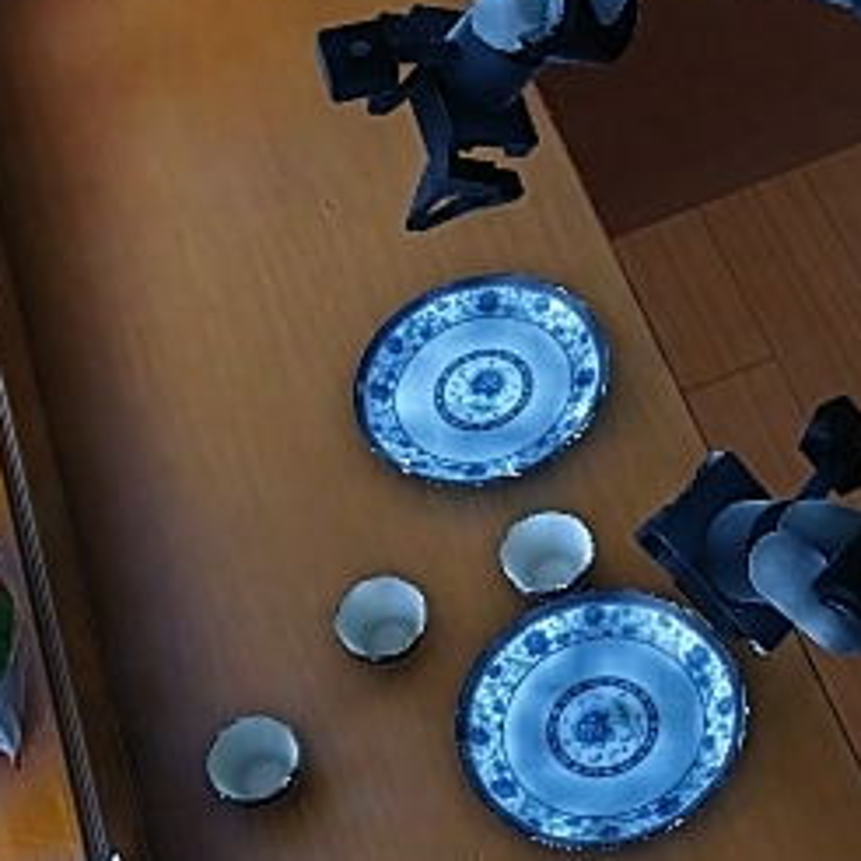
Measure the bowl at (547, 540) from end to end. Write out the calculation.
True size ≈ 5.9 cm
Opposite edges: (501, 556), (594, 556)
Apparent size = 594 - 501 = 93 px
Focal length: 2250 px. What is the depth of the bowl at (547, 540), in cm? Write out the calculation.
Distance = focal length * true size / apparent size = 2250 * 5.9 / 93 = 142.7 cm
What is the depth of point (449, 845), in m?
1.375
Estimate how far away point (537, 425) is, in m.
1.524
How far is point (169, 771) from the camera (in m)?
1.457
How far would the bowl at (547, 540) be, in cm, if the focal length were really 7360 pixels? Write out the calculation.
Distance = focal length * true size / apparent size = 7360 * 5.9 / 93 = 466.9 cm
